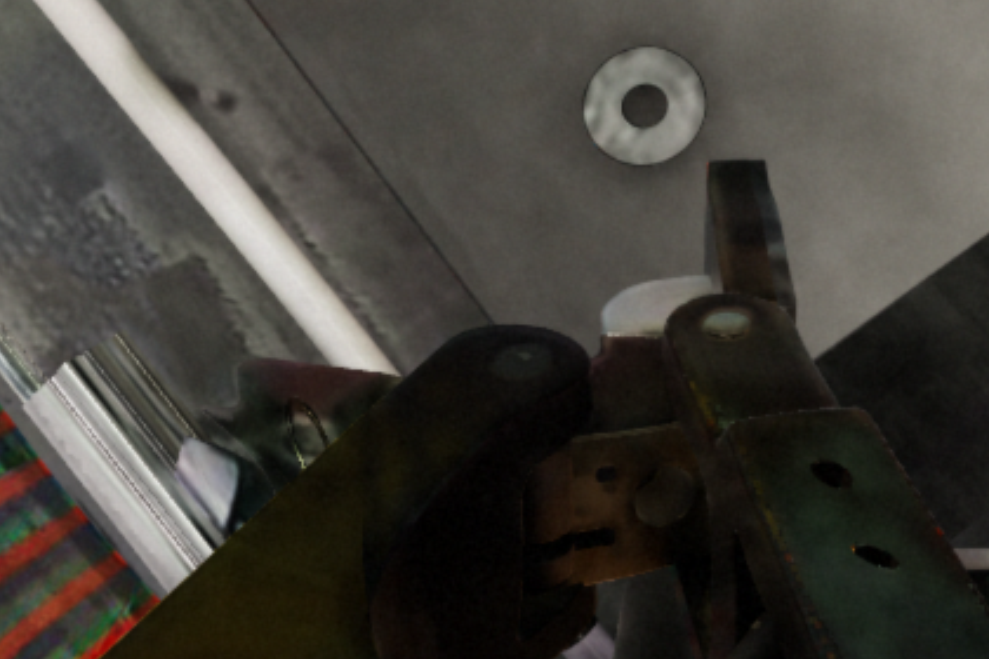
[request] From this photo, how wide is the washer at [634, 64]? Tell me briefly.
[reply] Just about 0.8in.
